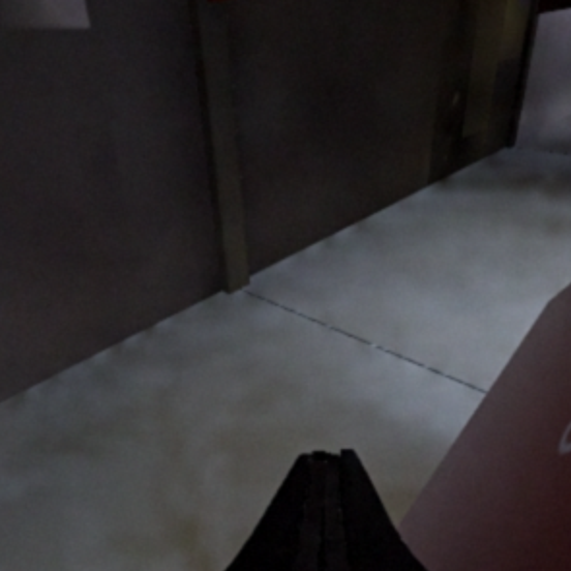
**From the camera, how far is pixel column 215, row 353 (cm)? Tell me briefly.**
The z-distance from the camera to pixel column 215, row 353 is 42.6cm.

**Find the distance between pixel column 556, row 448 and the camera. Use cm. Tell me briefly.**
The z-distance from the camera to pixel column 556, row 448 is 9.3cm.

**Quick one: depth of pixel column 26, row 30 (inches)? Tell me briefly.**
The range from the camera to pixel column 26, row 30 is 12.7in.

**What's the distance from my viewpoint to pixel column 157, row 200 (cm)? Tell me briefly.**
Relative to the camera, pixel column 157, row 200 sits at a depth of 43.5cm.

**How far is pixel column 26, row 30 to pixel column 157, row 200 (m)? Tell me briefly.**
distance from pixel column 26, row 30 to pixel column 157, row 200 is roughly 0.154m

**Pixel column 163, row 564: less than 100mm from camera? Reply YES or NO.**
NO

